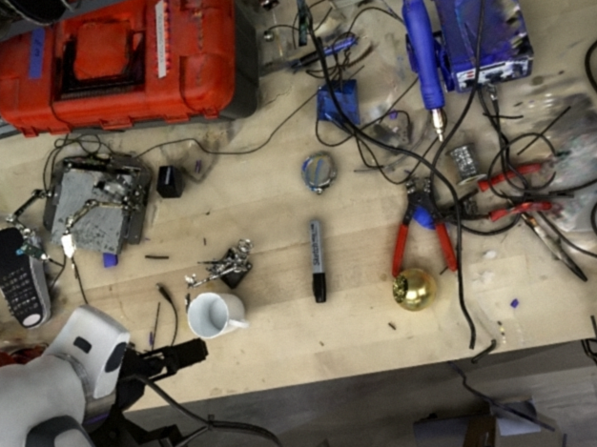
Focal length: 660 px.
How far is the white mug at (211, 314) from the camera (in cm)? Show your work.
Physical size ≈ 10.1 cm
Edges: (188, 321), (243, 305)
Size in the image = √((243 - 188)² + (321 - 305)²) = 57 px
Depth = focal length · physical size / size in the image = 660 · 10.1 / 57 = 116.9 cm
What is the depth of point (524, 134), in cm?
108.0
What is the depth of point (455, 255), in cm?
108.8
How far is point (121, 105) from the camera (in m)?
1.061
